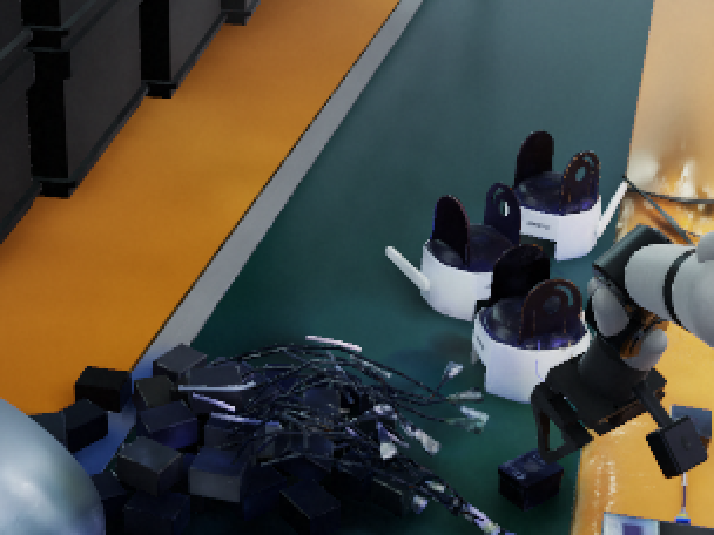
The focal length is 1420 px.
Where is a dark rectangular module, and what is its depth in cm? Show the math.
Location: (207, 465)
Endpoints: (188, 468), (250, 480)
Apparent span = √((250 - 188)² + (480 - 468)²) = 63 px
True span ≈ 5.9 cm
Distance = focal length × true span / apparent span = 1420 × 5.9 / 63 = 133.0 cm
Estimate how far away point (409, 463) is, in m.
1.349
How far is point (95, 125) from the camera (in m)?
2.054
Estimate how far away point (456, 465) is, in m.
1.425
